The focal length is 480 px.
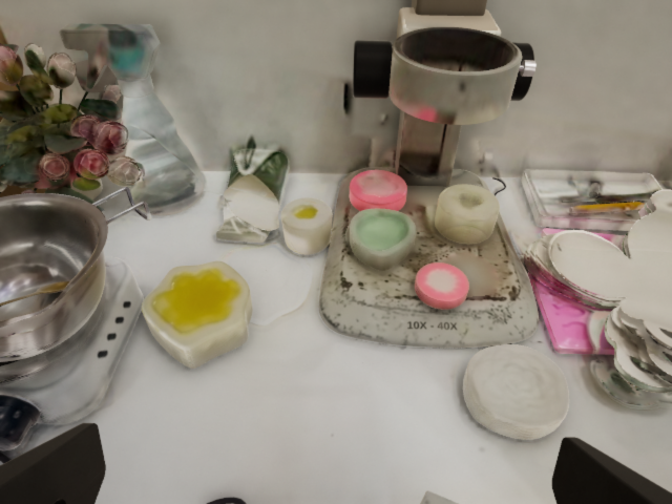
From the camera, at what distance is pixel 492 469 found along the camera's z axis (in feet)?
1.058

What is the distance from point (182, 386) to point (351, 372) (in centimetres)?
13.2

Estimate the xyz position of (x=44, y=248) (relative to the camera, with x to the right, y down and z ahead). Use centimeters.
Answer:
(-21.9, -0.3, 35.8)

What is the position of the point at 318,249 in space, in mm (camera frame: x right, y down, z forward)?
(-17, -3, 470)

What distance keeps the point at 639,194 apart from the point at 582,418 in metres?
0.303

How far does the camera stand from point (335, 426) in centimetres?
34.4

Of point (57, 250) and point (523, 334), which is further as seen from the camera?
point (523, 334)

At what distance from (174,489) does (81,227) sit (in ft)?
0.636

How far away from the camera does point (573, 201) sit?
1.729ft

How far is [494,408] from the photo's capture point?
1.091ft

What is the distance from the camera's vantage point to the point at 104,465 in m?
0.105

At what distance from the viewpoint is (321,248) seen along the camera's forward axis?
0.472 metres

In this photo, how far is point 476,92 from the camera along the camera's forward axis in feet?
1.037

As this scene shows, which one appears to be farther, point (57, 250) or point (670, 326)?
point (57, 250)

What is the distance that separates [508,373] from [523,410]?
0.029 metres

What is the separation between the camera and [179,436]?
13.35 inches

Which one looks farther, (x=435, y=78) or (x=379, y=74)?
(x=379, y=74)
